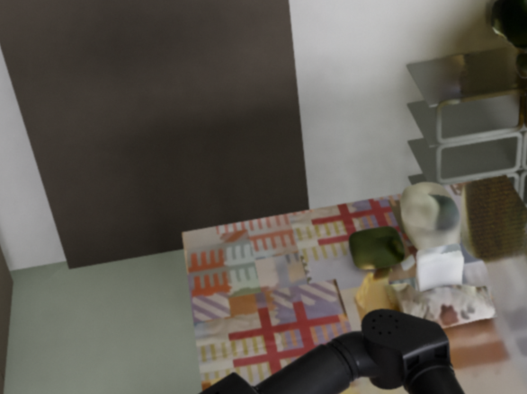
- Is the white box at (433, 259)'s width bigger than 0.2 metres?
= no
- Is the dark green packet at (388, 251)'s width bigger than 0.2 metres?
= no
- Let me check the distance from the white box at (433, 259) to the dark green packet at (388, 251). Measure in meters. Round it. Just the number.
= 0.2
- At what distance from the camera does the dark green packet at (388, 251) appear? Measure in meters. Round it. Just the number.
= 2.4
